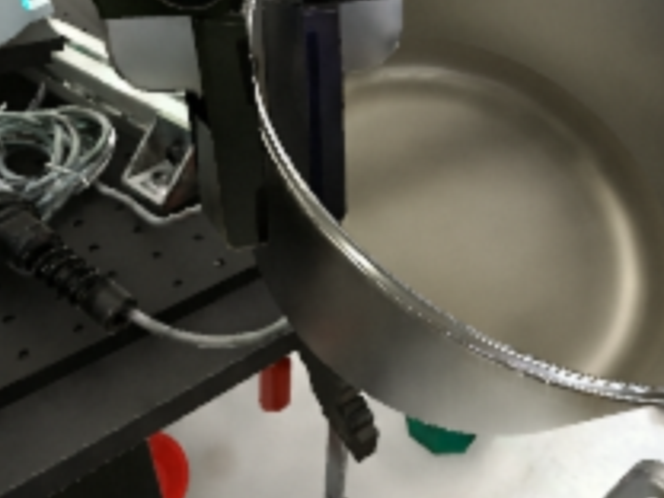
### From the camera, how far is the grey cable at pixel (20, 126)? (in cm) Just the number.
35.8

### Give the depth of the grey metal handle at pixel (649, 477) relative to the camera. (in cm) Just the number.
36.9

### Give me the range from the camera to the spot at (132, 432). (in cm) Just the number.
26.7

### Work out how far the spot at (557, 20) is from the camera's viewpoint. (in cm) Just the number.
16.6

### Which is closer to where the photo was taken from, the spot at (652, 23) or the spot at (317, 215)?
spot at (317, 215)

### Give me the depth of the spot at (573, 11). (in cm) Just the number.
16.2

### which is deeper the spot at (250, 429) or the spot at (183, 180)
spot at (250, 429)

